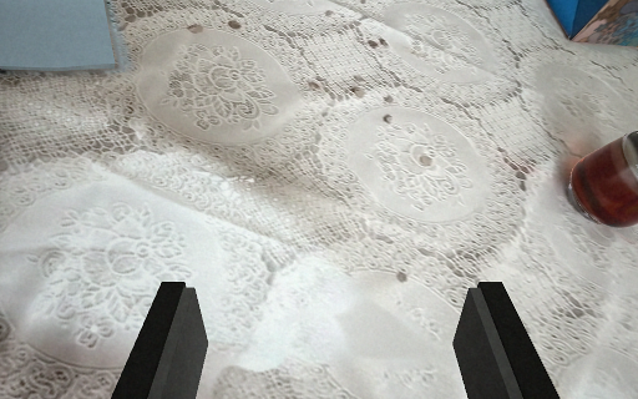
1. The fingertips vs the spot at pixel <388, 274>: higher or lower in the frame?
lower
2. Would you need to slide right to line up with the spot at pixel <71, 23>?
no
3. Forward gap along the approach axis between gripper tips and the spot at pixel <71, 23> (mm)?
205 mm
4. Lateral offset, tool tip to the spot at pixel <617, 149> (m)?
right by 0.200 m
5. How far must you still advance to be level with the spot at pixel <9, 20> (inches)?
7.6 in
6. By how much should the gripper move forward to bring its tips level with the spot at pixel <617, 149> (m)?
0.176 m
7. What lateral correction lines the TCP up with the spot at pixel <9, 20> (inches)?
left by 7.6 in
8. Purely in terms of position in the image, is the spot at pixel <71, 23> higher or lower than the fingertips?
higher
